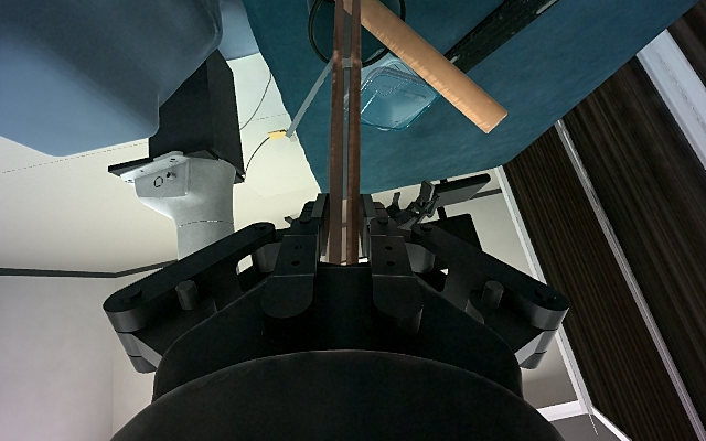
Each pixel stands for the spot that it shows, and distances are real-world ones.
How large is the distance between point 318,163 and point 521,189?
3.490ft

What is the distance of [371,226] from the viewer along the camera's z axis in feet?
0.372

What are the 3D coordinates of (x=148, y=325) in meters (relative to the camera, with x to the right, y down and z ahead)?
(-0.057, 0.029, 0.072)

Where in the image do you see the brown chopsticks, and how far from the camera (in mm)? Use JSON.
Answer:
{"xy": [343, 193], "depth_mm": 163}

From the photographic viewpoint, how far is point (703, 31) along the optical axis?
635 mm

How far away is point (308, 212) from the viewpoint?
13.8 cm

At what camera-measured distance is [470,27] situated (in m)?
0.392

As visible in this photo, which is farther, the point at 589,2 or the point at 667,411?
the point at 667,411

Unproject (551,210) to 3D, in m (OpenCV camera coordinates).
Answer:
(0.777, -0.041, 1.022)

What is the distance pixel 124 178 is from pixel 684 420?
1443 mm

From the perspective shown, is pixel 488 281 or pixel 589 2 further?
pixel 589 2

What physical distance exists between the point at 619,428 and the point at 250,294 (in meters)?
1.559

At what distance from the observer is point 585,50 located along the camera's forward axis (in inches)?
19.39

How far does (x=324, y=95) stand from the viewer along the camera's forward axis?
46.4 cm

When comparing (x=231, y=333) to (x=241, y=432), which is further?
(x=231, y=333)

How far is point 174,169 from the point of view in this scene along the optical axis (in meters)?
0.540

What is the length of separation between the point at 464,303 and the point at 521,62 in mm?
580

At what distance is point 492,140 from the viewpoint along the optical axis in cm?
78.8

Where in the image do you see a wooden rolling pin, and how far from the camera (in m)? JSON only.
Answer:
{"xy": [417, 50], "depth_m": 0.241}
